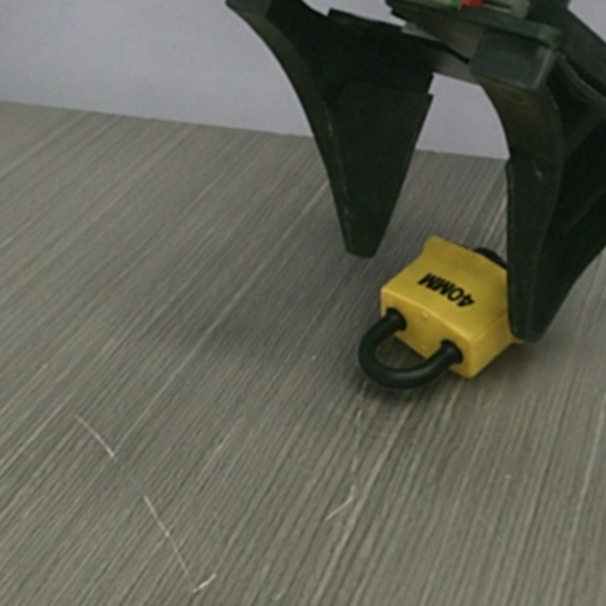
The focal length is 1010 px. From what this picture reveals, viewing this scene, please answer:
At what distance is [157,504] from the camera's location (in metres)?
0.331

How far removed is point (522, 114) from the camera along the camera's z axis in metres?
0.273

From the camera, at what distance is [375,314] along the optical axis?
0.402 m

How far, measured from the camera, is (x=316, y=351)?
0.387 m

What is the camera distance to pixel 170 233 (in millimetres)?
471

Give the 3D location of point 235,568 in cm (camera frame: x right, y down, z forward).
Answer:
(-2.0, 7.8, 30.6)

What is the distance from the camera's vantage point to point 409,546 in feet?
1.001

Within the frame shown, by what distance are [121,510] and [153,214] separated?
0.627 feet

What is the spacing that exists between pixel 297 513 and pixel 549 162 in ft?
0.438

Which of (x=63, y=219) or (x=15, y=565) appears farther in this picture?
(x=63, y=219)

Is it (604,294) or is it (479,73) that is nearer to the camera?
(479,73)

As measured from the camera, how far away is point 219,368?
1.261 feet

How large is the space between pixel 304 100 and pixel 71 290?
5.69 inches

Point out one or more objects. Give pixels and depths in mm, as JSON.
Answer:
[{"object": "yellow padlock", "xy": [441, 327], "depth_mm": 356}]

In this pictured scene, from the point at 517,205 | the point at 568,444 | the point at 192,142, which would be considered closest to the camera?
the point at 517,205

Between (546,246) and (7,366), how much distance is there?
0.695 feet

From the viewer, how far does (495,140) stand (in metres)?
0.552

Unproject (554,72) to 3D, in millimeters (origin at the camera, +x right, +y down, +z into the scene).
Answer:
(67, -61, 261)
